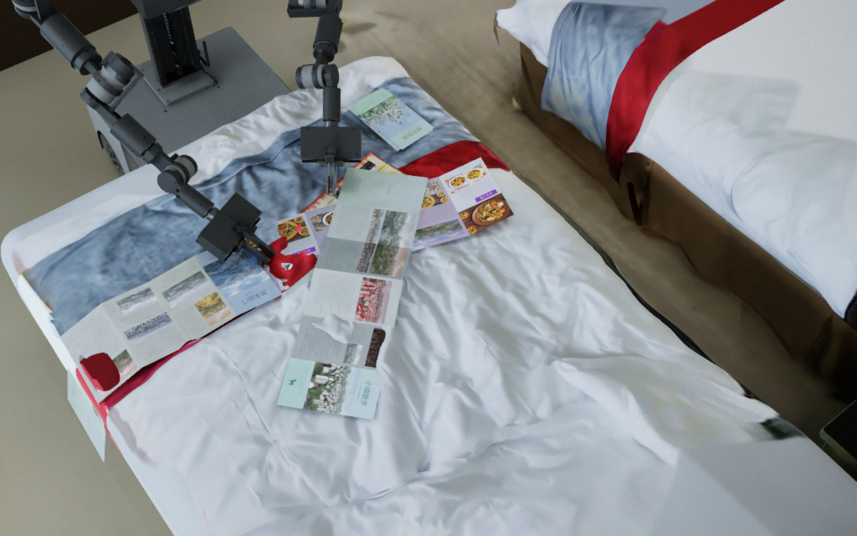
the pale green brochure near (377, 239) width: 0.22 meters
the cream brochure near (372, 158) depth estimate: 2.70 meters
